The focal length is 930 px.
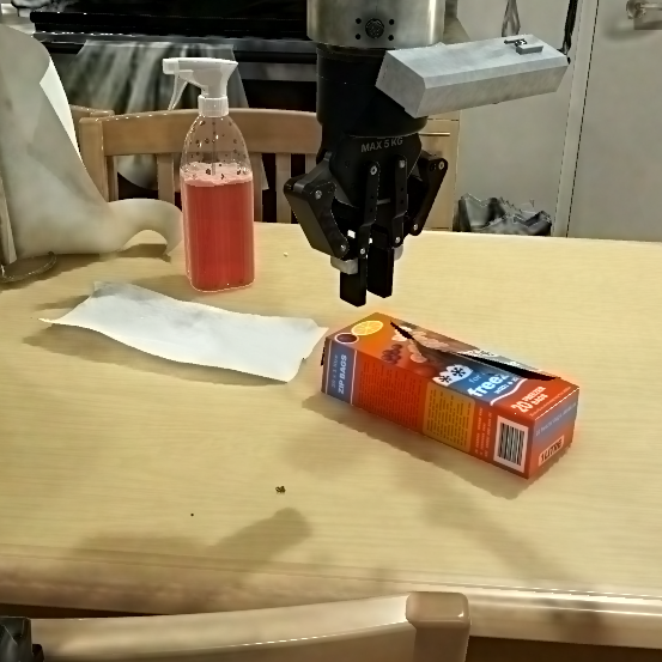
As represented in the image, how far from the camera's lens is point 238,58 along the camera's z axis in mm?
2138

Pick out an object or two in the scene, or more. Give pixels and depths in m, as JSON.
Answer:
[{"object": "orange zip bag box", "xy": [466, 413], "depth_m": 0.750}, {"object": "flat white packaging", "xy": [201, 335], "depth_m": 0.959}, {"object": "paper towel roll", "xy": [11, 200], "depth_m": 1.117}, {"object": "spray bottle", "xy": [218, 217], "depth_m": 1.028}]

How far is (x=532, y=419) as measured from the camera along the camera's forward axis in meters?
0.708

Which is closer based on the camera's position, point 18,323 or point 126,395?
point 126,395

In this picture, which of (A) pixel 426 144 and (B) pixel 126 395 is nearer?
(B) pixel 126 395

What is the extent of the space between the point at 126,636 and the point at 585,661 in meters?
0.386

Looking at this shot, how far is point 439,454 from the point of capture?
0.763 meters

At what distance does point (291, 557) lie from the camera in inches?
25.25

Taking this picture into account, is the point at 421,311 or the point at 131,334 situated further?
the point at 421,311

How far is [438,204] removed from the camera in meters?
2.427

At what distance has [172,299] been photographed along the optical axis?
103.1cm

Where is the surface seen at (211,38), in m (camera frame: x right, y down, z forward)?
(-0.275, -0.672, 2.180)

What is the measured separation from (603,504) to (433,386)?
16.3cm

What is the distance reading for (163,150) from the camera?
4.659ft

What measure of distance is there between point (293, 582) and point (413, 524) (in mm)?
105

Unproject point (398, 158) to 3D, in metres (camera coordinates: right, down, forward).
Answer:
(0.045, -0.116, 0.634)

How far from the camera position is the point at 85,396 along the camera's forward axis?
33.16 inches

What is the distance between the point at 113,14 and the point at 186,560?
1832mm
